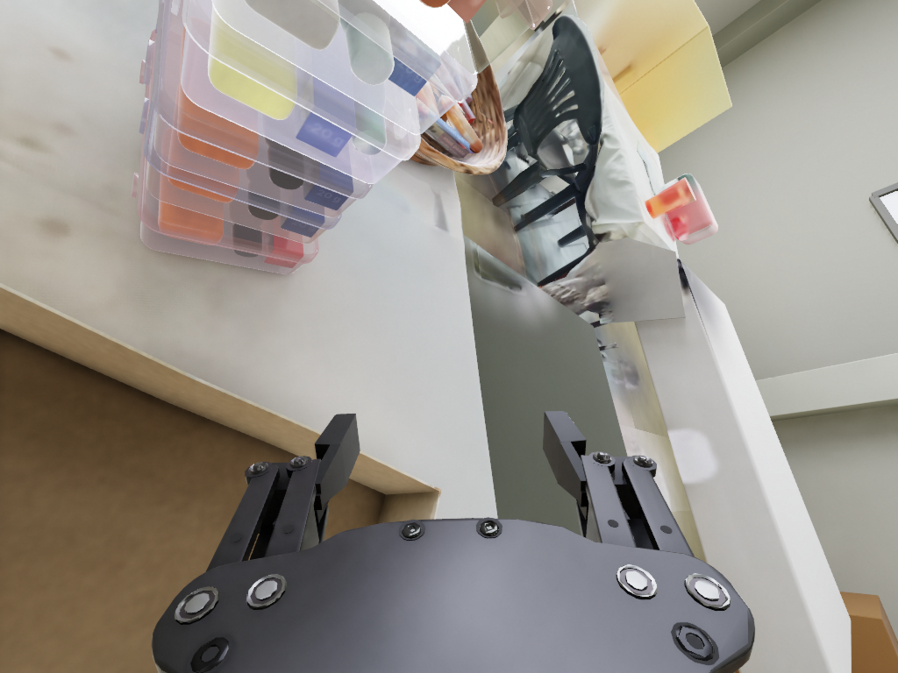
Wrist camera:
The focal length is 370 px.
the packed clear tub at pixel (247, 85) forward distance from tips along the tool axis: 2.4 inches.
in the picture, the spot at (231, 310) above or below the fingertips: Above.
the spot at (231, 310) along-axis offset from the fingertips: 5.7 inches.
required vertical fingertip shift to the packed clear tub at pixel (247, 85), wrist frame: Up by 5.0 inches.
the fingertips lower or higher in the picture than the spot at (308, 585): Higher.
